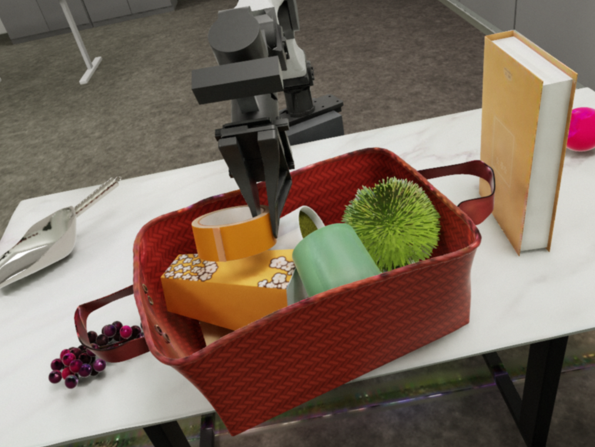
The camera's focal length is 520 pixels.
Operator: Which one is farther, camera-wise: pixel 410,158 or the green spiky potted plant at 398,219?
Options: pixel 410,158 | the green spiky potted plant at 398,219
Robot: pixel 410,158
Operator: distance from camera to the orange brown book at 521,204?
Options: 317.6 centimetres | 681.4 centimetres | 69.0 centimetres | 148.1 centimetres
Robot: 69.0 centimetres
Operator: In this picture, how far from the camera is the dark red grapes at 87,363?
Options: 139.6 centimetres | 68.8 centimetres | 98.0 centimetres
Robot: 68.8 centimetres
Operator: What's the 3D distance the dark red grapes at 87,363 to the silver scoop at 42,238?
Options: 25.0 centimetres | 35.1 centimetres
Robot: 35.1 centimetres
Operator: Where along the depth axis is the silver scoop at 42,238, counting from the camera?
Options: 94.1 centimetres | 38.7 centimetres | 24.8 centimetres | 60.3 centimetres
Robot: 94.1 centimetres
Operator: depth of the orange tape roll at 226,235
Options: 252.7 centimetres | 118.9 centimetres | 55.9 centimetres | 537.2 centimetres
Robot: 55.9 centimetres
